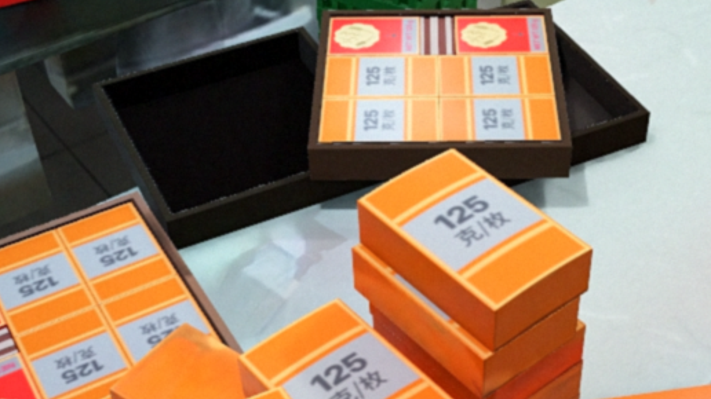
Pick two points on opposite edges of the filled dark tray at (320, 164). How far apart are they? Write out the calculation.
Physical size ≈ 33.1 cm
Opposite edges: (312, 95), (563, 93)
Size in pixels = √((563 − 312)² + (95 − 93)²) = 251 px
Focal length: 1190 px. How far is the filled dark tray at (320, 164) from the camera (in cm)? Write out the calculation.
Distance from the camera = focal length × physical size ÷ size in pixels = 1190 × 33.1 ÷ 251 = 156.9 cm
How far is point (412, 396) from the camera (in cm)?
87.4
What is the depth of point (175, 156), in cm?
164.5
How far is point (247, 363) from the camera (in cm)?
90.1
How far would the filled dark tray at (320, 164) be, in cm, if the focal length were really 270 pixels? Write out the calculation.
Distance from the camera = focal length × physical size ÷ size in pixels = 270 × 33.1 ÷ 251 = 35.6 cm
